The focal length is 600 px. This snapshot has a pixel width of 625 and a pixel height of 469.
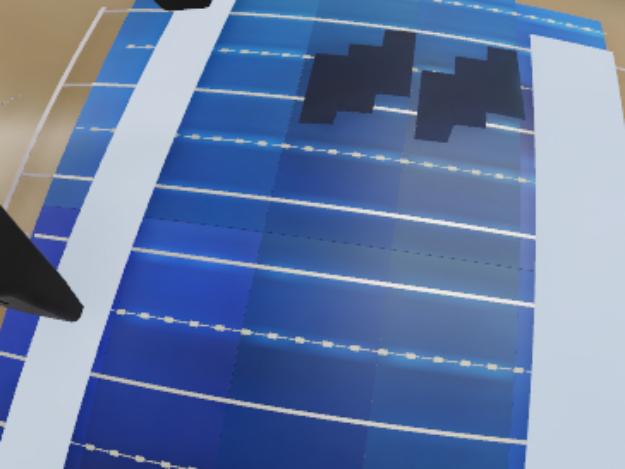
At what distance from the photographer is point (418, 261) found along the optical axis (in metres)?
0.153

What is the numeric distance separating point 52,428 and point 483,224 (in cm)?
12.5

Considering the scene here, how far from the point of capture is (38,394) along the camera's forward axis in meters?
0.141

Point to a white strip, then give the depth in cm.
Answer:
(114, 224), 16.2 cm

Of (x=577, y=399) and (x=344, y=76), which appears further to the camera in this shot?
(x=344, y=76)

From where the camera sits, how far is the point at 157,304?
0.151 meters

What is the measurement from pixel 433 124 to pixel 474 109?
0.015m

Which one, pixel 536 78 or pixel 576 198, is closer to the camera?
pixel 576 198

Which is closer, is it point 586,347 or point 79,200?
point 586,347

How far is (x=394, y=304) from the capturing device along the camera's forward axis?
148mm

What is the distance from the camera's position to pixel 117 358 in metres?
0.145

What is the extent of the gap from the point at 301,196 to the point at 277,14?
0.244 feet

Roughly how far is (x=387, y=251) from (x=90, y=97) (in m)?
0.110

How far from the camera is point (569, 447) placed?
128 mm

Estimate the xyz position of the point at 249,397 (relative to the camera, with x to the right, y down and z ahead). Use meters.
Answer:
(-0.015, 0.039, 0.139)

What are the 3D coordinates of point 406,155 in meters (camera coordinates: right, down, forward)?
(0.026, -0.023, 0.168)

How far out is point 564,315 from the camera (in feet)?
0.471

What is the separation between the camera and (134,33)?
0.198m

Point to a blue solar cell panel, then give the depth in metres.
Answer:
(364, 229), 0.158 metres
